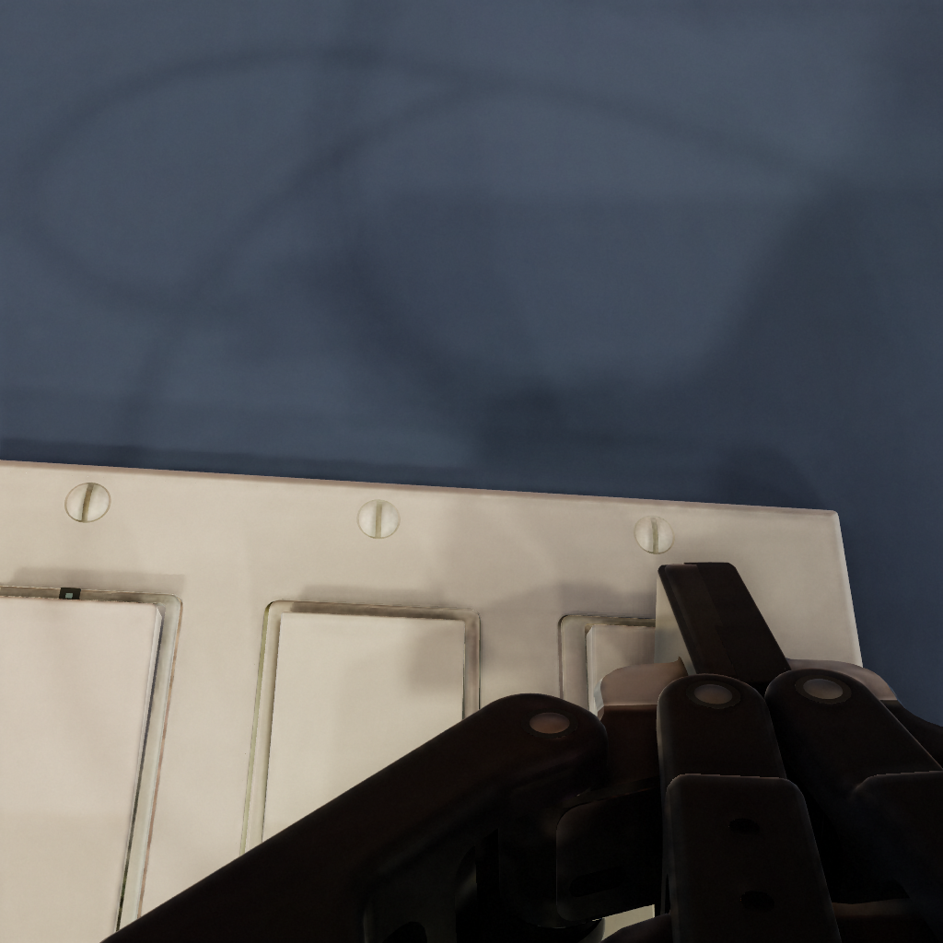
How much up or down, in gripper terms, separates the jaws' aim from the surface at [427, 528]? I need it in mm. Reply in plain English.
The up/down offset of the surface at [427, 528] from the tool axis, in the gripper frame, is 9 mm up.
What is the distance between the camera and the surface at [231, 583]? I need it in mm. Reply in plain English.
The surface at [231, 583] lies at roughly 174 mm from the camera.
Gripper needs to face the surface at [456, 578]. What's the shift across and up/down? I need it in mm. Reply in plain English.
For the TCP to aim directly at the surface at [456, 578], the required in-plane correction is 36 mm left and 2 mm up.
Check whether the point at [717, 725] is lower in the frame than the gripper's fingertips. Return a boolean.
True.
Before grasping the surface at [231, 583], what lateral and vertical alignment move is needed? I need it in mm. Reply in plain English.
You point straight at the surface at [231, 583] after moving 70 mm left and 4 mm up.
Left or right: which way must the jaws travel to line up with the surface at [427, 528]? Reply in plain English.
The side of the gripper that the surface at [427, 528] is on is the left.
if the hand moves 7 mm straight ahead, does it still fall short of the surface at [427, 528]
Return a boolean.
True
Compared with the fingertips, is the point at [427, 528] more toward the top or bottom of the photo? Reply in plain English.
The point at [427, 528] is closer to the top edge than the fingertips.
